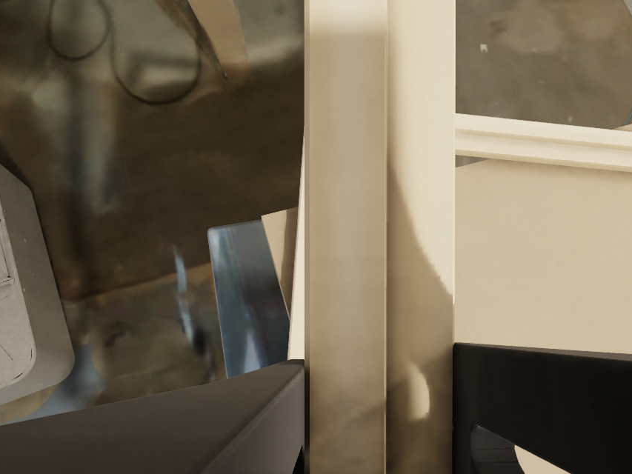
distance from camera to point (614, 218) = 303 millimeters.
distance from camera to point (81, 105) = 1307 millimeters.
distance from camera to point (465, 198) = 297 millimeters.
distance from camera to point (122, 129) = 1298 millimeters.
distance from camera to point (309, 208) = 63 millimeters.
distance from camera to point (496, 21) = 1538 millimeters.
